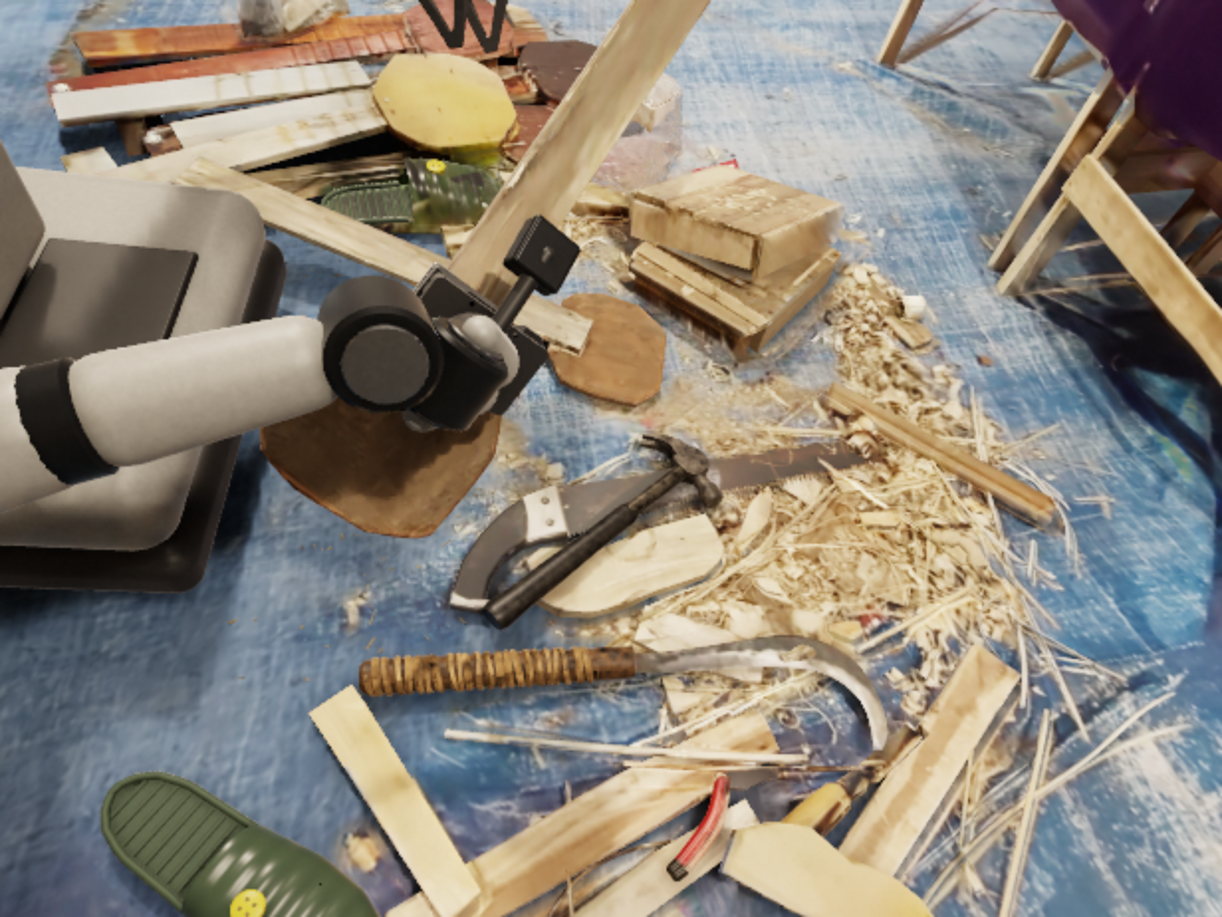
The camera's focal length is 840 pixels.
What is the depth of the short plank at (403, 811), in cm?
84.7
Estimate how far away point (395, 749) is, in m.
0.863
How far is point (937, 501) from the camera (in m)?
1.127
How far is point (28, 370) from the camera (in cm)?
42.0
